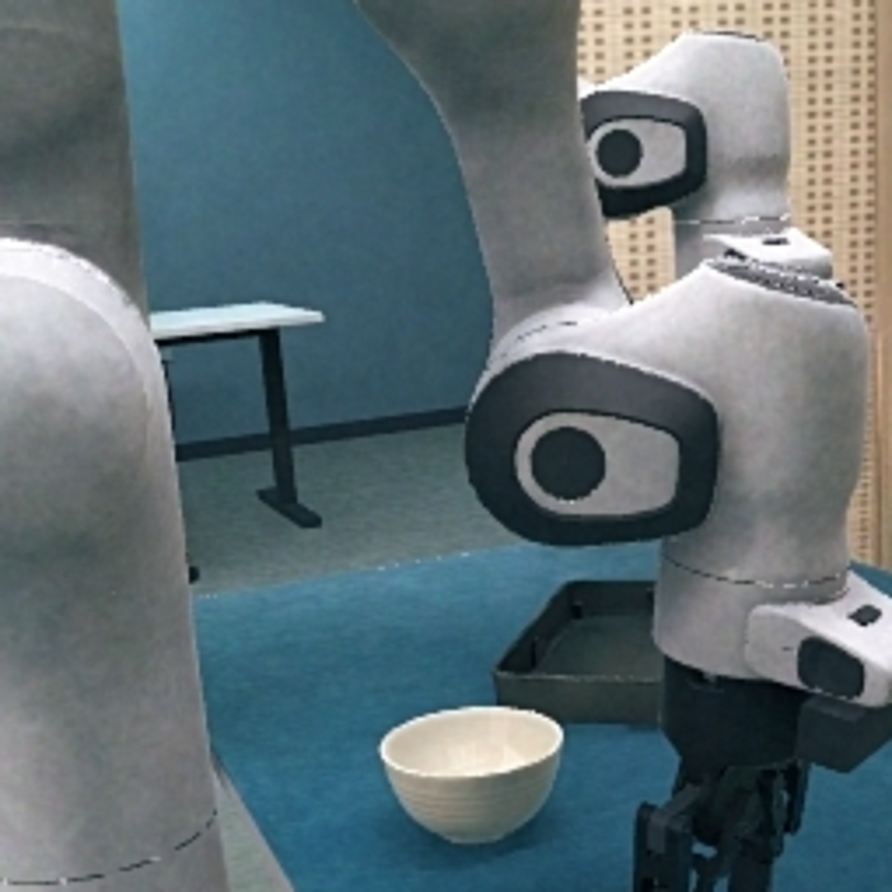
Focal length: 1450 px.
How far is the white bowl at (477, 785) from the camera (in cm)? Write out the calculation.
Actual size ≈ 10.5 cm
Edge pixels: (389, 774), (556, 774)
Size in the image = 556 - 389 = 167 px
Distance from the camera = focal length * actual size / size in the image = 1450 * 10.5 / 167 = 91.2 cm
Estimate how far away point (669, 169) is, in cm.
101.9
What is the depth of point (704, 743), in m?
0.676
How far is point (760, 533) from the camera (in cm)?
63.3
